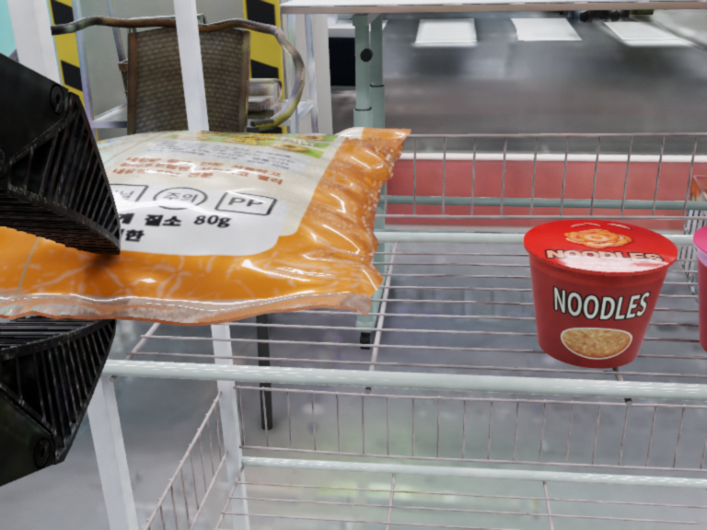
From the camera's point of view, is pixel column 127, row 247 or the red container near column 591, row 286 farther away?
The red container near column 591, row 286.
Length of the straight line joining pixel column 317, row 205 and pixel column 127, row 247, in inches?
2 inches.
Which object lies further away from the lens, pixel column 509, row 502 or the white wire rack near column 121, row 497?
Pixel column 509, row 502.
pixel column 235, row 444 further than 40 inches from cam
No.
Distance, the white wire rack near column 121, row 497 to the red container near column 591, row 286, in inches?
14 inches.
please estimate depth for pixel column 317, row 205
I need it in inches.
9 inches.
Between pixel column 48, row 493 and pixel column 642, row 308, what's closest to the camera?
Pixel column 642, row 308.
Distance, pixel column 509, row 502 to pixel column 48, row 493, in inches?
30 inches.
